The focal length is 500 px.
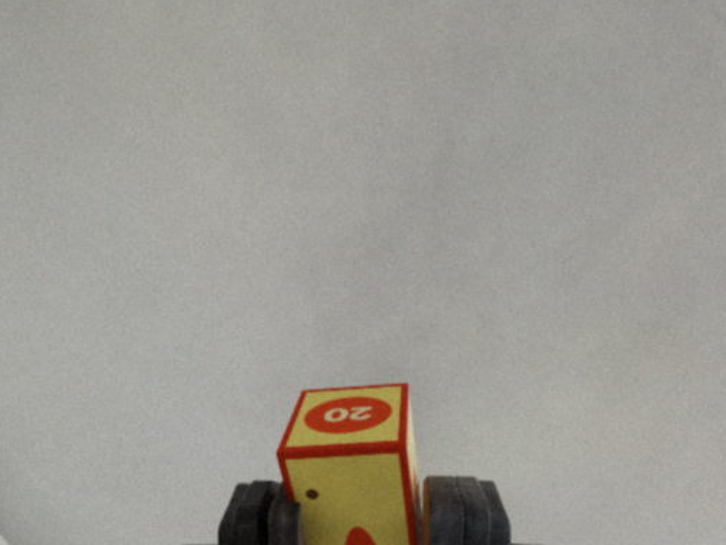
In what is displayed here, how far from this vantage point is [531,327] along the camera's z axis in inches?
6.88

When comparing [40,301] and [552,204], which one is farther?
[40,301]

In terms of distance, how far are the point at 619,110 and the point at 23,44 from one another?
0.198 m

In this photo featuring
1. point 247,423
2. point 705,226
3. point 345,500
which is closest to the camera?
point 345,500

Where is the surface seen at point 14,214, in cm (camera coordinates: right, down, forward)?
(-13.2, -1.7, 20.7)

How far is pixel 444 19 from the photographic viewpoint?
6.63 inches

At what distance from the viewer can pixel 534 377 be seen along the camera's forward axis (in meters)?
0.177

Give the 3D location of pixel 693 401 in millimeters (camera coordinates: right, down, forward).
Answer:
(118, 48, 167)

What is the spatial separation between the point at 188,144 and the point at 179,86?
0.059ft

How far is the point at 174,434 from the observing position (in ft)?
0.687

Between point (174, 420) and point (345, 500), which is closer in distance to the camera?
point (345, 500)

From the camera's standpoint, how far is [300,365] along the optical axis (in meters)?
0.194

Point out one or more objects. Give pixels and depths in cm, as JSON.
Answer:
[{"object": "yellow box", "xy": [367, 434], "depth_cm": 10.1}]

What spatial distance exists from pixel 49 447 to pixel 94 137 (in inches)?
5.36

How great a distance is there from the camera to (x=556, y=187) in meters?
0.168

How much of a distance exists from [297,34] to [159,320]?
0.372ft

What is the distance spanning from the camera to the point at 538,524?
7.25 inches

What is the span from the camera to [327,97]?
0.178m
